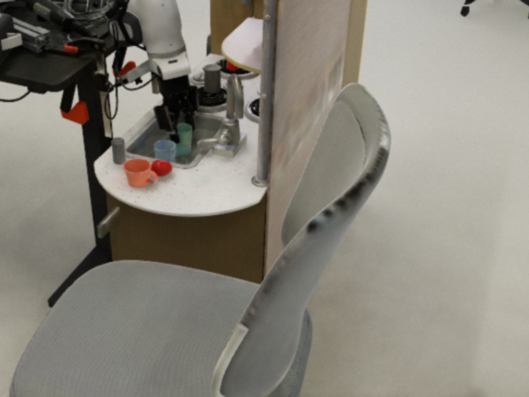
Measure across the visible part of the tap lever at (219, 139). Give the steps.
True span ≈ 7.4 cm
Edge pixels: (200, 147), (231, 135)
Span in the image = √((231 - 200)² + (147 - 135)²) = 33 px
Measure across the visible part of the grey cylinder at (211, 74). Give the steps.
True span ≈ 7.1 cm
Edge pixels: (211, 64), (211, 92)
Span in the image = 92 - 64 = 28 px
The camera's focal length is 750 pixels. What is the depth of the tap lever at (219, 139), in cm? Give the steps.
Depth = focal length × true span / span in the image = 750 × 7.4 / 33 = 168.2 cm
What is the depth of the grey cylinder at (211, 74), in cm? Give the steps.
Depth = focal length × true span / span in the image = 750 × 7.1 / 28 = 190.2 cm
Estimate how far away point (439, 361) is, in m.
1.926
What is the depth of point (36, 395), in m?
1.193
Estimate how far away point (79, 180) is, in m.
2.603
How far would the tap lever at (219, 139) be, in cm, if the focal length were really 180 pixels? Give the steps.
Depth = focal length × true span / span in the image = 180 × 7.4 / 33 = 40.4 cm
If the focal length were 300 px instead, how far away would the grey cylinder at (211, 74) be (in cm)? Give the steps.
Depth = focal length × true span / span in the image = 300 × 7.1 / 28 = 76.1 cm
